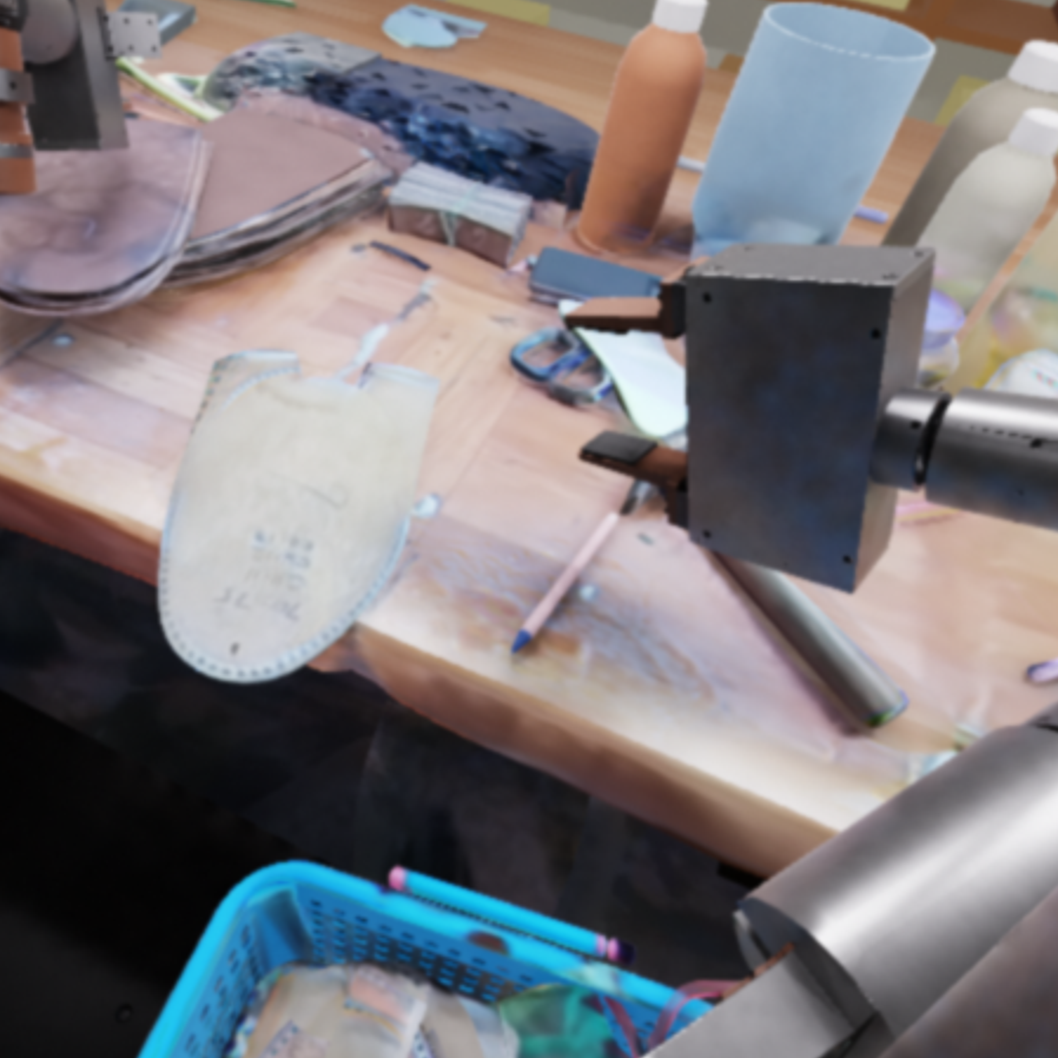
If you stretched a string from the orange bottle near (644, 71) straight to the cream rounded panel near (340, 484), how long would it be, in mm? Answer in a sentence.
A straight line from the orange bottle near (644, 71) to the cream rounded panel near (340, 484) would be 451 millimeters long.
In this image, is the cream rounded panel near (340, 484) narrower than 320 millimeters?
Yes.
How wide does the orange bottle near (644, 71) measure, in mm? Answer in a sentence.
From the image, the width of the orange bottle near (644, 71) is estimated at 73 millimeters.
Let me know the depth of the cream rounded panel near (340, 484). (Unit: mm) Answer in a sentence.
The range from the camera to the cream rounded panel near (340, 484) is 516 millimeters.
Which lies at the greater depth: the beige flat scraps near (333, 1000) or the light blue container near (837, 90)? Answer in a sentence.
Of the beige flat scraps near (333, 1000) and the light blue container near (837, 90), the one sitting further away is the light blue container.
